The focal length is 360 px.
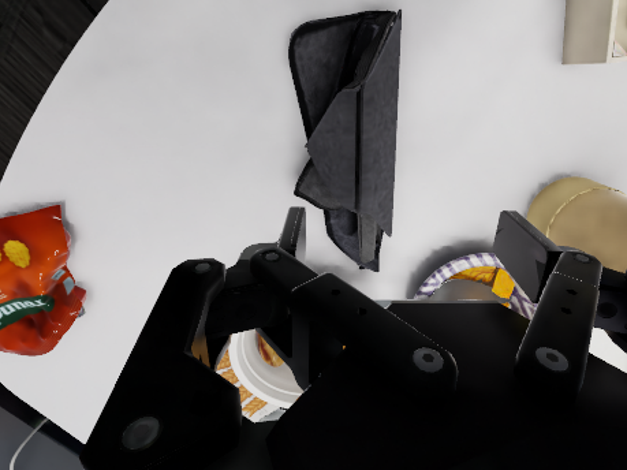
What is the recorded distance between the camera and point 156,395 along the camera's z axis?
74 mm

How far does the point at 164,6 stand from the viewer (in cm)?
31.6

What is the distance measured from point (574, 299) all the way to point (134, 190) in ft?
1.301

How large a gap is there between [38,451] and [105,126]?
1604 mm

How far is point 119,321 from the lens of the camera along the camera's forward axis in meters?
0.464

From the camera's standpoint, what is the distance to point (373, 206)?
0.329 meters

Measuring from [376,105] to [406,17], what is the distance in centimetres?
9.8

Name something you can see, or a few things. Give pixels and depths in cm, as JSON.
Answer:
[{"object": "wooden tray", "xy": [593, 37], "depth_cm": 26.2}, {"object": "red snack bag", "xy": [26, 272], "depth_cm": 40.4}, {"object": "black cloth", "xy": [359, 196], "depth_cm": 31.8}]

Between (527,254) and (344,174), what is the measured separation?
0.649ft

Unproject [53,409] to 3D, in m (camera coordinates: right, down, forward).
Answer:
(-0.309, 0.206, 0.525)

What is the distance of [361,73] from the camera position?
281 mm

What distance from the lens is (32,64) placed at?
41.19 inches

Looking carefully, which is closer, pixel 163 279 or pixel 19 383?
pixel 163 279

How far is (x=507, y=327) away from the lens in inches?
3.46

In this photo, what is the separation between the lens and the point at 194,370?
7.8 cm

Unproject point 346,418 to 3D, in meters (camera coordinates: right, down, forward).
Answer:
(0.007, 0.032, 0.070)

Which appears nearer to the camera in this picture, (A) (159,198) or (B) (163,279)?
(A) (159,198)

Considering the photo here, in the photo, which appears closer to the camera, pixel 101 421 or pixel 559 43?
pixel 101 421
